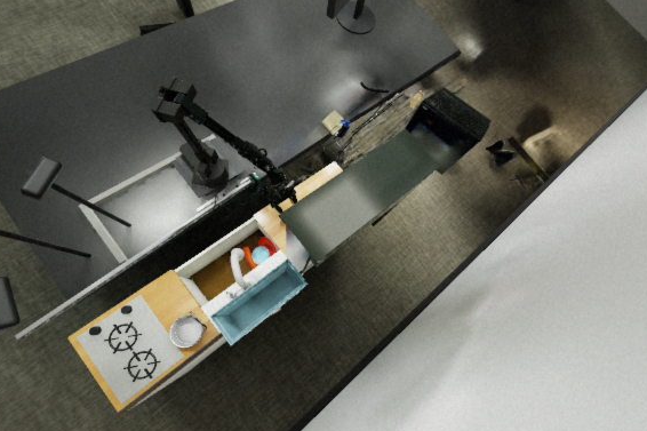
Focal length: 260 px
The object referred to as the blue bin at (x=254, y=303) is roughly 10.3 inches long.
From the image, the width of the blue bin at (x=254, y=303) is estimated at 3.8 inches.
The direct distance between the black box at (x=469, y=121) and the pot at (x=178, y=335) works out to 67.0 inches.
The distance between the lens and the black box at (x=469, y=121) is 56.9 inches.
